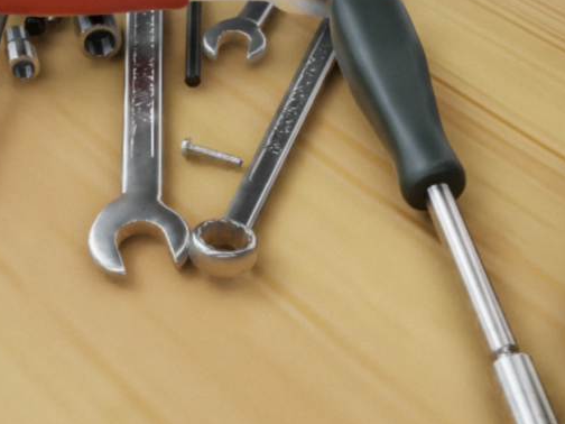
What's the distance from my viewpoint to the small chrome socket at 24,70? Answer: 32.0 centimetres
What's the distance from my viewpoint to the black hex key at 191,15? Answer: 34.1 centimetres
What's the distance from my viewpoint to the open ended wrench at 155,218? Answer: 27.2 centimetres
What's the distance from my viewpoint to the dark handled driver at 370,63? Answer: 29.8 centimetres
